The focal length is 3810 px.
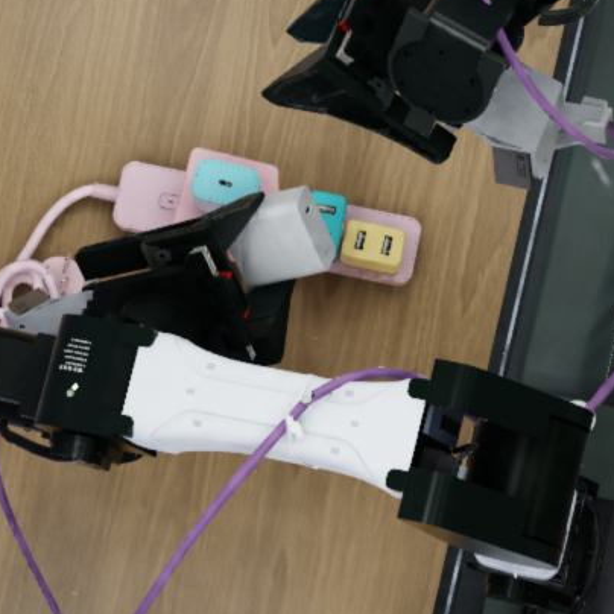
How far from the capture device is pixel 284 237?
236.8cm

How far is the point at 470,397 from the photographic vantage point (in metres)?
2.077

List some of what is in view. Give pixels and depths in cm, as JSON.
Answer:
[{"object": "white plug adapter", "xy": [274, 253], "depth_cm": 237.7}, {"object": "yellow plug", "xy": [363, 242], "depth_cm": 250.7}]

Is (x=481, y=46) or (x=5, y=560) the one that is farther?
(x=5, y=560)

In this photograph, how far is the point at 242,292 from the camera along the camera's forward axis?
2.323m

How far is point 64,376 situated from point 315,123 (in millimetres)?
464

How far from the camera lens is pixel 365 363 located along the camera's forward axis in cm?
255.7

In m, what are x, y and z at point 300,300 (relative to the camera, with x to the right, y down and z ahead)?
(-0.005, -0.005, 2.563)

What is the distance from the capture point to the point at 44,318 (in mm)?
2342

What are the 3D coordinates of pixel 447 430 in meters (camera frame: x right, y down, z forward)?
(0.077, 0.068, 2.105)

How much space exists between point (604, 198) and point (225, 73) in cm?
26.9

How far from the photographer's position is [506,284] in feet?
8.456

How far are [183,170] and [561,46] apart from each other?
0.904 feet

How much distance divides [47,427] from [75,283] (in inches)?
14.74

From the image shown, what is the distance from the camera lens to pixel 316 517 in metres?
2.542

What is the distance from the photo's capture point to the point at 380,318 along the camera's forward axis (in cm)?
256.2
